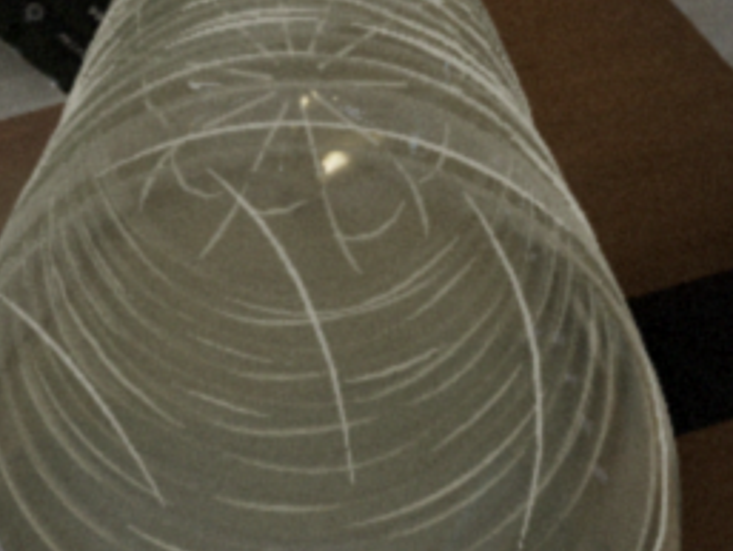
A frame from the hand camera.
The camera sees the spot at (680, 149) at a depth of 1048 mm.
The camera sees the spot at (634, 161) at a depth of 1049 mm.
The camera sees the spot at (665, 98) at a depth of 1035 mm.
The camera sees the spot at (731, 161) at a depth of 1052 mm.
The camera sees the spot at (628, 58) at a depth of 1025 mm.
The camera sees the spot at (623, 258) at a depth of 1073 mm.
